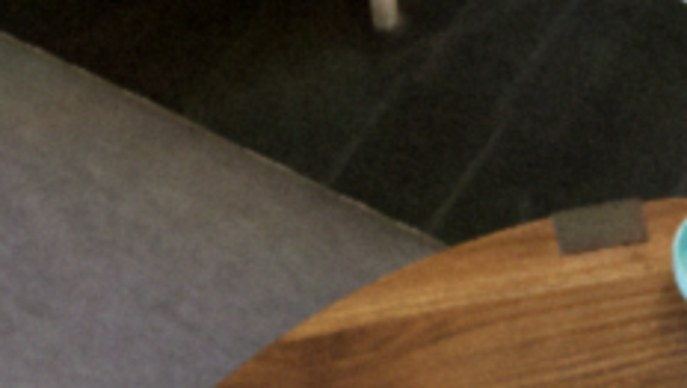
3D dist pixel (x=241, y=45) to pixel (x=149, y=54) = 0.1 metres
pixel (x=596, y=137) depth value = 2.6 metres
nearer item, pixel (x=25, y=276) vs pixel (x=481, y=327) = Pixel (x=481, y=327)
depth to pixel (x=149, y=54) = 2.7 metres
